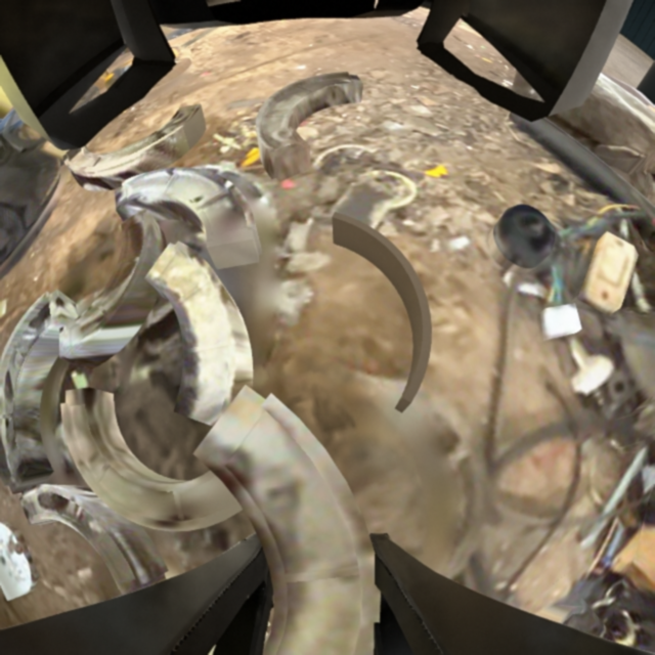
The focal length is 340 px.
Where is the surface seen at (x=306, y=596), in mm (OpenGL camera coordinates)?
(-5, -62, -62)

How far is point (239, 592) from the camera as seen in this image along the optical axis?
0.047 meters

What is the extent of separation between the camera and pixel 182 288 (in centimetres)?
15.5

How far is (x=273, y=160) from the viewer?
19.6 cm

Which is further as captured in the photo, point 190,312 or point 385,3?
point 190,312

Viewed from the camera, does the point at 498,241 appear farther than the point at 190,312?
Yes

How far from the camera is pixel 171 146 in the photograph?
0.210 meters

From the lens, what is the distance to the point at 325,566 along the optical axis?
0.214 ft

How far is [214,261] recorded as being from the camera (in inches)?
6.76

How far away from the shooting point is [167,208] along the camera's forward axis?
186 millimetres

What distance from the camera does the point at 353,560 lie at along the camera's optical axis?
6.6cm

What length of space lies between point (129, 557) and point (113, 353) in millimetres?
108

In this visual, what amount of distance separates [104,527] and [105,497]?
0.015m

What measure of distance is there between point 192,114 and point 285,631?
0.979 ft

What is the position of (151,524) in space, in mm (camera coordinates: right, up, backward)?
(-73, -82, -112)

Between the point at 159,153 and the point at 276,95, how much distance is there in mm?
103

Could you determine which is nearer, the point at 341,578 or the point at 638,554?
the point at 341,578
